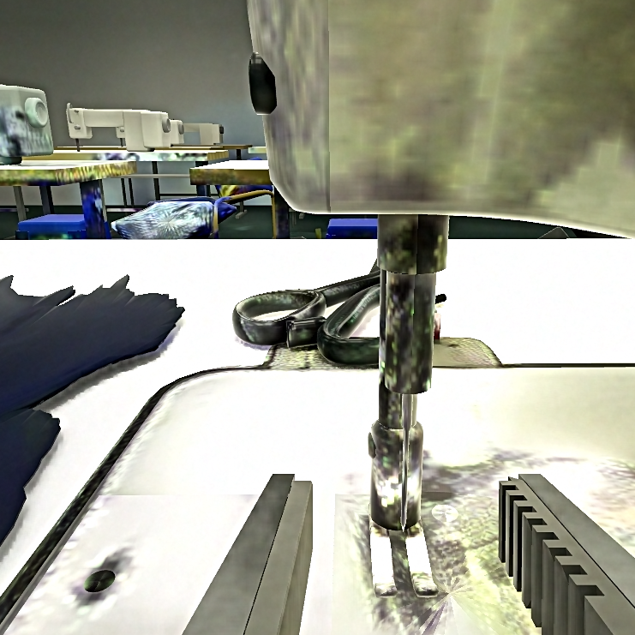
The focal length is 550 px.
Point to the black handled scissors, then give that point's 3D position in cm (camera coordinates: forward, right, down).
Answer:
(336,347), at (18.7, 0.7, 1.0)

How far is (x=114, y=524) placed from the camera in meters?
0.116

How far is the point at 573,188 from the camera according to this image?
6.4 centimetres

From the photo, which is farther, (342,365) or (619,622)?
(342,365)

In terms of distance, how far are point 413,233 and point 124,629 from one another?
78mm

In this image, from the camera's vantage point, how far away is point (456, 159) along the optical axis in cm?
6.4

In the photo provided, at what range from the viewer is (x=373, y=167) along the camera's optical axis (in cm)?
6.4

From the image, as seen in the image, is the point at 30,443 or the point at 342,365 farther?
the point at 342,365

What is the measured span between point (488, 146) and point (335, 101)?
19mm

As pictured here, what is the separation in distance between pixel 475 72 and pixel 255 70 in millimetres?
24

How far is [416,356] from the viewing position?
0.078 meters

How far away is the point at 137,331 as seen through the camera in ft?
0.698

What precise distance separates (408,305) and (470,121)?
1.02 inches

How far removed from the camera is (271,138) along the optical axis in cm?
6.6

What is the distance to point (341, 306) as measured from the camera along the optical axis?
8.84 inches

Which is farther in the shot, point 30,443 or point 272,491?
point 30,443

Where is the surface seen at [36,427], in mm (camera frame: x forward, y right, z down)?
(149, -73, 28)

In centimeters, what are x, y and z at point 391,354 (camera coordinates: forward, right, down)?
(8.0, 1.1, 0.5)
